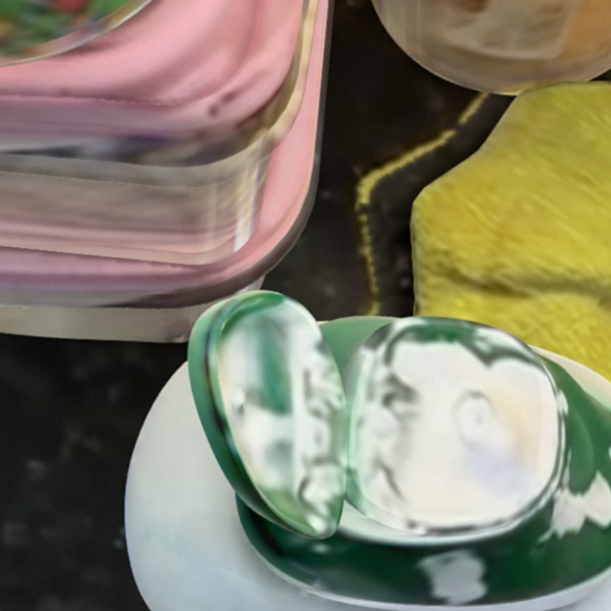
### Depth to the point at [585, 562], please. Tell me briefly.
24.6 cm, roughly.

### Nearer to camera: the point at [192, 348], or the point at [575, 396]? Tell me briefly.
Going with the point at [192, 348].

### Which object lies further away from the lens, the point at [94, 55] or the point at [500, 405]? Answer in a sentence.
The point at [94, 55] is further away.

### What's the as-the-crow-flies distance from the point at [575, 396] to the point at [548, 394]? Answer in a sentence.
It's about 1.4 cm.

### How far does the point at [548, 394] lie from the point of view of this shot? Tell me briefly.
23.3 cm.

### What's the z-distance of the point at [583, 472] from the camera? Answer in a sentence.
The depth is 24.3 cm.

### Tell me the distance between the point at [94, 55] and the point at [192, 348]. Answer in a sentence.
I'd say 15.1 cm.

